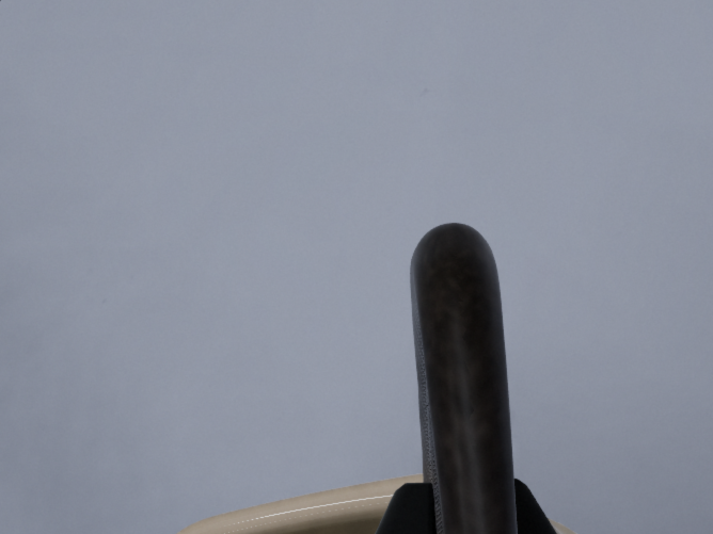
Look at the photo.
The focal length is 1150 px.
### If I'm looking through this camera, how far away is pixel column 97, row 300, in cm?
42.9 cm

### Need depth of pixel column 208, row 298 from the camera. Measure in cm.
40.0 cm

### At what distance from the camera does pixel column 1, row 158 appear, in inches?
19.5 in

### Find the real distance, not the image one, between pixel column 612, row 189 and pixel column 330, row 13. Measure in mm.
147 mm

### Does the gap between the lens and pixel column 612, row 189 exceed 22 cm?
yes

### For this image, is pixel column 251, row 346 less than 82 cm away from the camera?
yes

